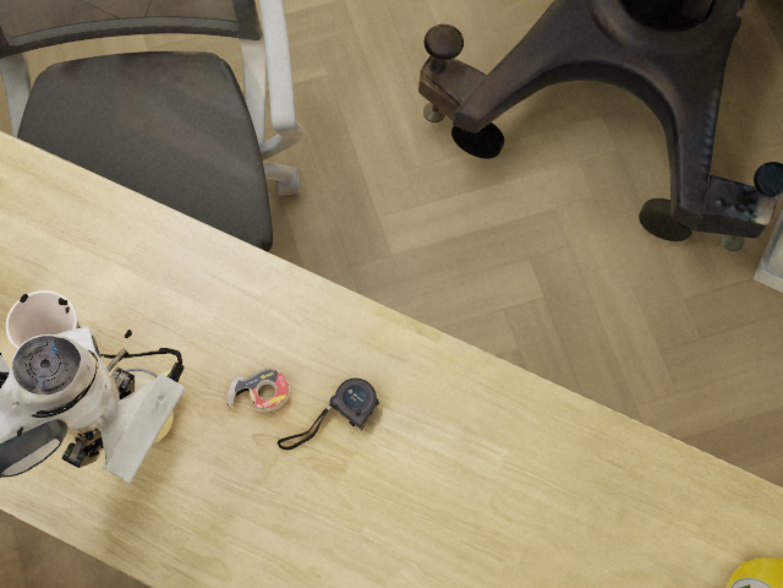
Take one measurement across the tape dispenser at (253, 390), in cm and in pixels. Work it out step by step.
Actual size ~ 8.8 cm
Opposite edges: (229, 390), (289, 390)
Apparent size = 289 - 229 = 60 px
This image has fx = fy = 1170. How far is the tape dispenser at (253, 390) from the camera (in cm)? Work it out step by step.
Depth = focal length * actual size / apparent size = 1170 * 8.8 / 60 = 171.6 cm
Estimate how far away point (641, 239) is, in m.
2.567
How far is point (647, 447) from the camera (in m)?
1.698
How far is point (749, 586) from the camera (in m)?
1.603
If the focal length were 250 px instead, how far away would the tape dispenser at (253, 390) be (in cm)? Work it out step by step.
Depth = focal length * actual size / apparent size = 250 * 8.8 / 60 = 36.7 cm
